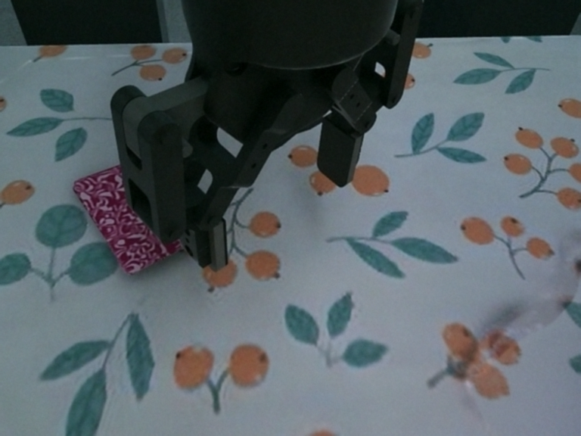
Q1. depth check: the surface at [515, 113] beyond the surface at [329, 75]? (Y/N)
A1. Y

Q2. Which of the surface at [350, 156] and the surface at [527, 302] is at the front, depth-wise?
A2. surface at [350, 156]

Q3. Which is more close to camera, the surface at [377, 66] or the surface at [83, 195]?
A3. surface at [83, 195]

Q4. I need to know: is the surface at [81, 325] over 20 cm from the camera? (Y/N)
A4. Y

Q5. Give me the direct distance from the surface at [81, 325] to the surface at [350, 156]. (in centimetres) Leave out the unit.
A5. 17.5

